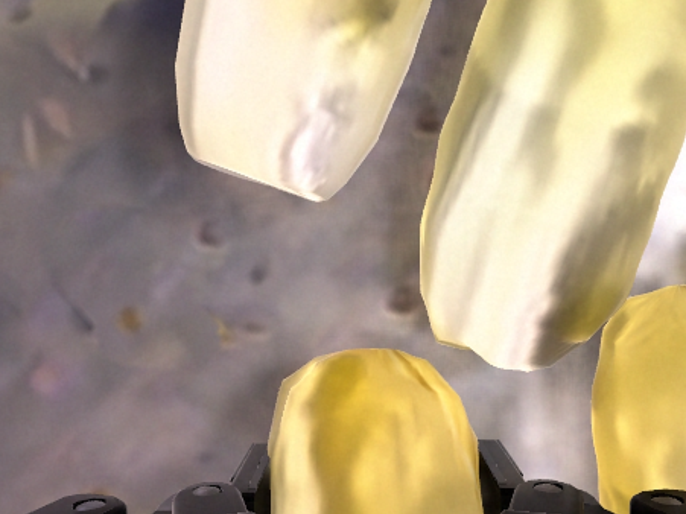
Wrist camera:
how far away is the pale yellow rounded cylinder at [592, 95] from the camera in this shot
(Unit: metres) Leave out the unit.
0.127
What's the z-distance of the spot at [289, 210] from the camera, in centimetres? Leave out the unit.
17.5
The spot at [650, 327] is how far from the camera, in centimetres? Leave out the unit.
13.9
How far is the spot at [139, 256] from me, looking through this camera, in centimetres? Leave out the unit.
17.6
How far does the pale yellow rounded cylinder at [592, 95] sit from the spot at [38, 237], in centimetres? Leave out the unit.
14.0
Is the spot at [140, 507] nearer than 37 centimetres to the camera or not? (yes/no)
yes
